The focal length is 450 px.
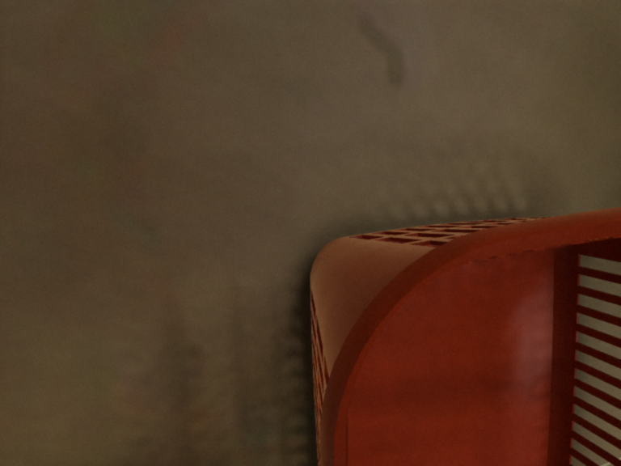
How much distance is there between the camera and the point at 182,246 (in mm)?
179

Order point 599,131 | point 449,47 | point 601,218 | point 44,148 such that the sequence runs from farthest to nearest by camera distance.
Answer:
point 599,131, point 449,47, point 44,148, point 601,218

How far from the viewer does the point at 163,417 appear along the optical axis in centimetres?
19.0

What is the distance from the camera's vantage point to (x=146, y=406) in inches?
7.38

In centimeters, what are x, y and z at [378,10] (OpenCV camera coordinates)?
(2.7, -8.8, 18.0)

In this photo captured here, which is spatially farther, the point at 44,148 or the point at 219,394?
the point at 219,394

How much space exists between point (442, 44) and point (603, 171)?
101 millimetres

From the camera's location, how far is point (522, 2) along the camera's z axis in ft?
0.629

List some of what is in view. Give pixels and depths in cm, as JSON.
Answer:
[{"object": "red plastic basket", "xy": [429, 354], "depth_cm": 20.5}]

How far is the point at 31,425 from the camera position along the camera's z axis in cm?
17.9

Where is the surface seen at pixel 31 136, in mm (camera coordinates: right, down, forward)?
(-100, -34, 162)

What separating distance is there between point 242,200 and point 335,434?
11.7 centimetres

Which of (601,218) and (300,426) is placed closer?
(601,218)

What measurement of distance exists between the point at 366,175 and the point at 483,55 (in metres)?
0.072

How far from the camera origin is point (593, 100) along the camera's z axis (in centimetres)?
20.7

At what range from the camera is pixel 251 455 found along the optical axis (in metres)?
0.201

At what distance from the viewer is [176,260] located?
180 mm

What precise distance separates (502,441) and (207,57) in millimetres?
221
